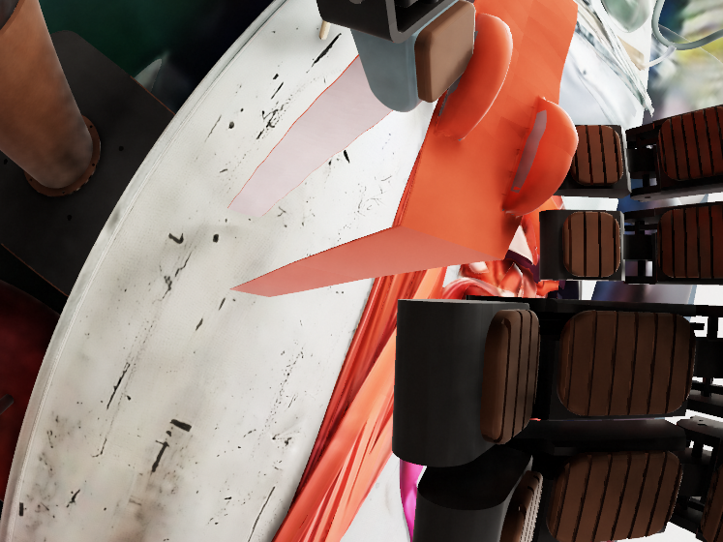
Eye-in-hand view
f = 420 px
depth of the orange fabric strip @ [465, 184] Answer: about 0.105 meters
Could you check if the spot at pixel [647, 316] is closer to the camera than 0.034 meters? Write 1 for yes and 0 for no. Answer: 0
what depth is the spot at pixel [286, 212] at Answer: about 0.440 meters
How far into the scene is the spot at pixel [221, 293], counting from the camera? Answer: about 0.409 meters
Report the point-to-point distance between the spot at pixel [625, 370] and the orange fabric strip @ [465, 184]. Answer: about 0.063 meters
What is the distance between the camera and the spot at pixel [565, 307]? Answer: about 0.062 meters
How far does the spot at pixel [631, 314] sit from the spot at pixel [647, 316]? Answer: about 0.003 meters
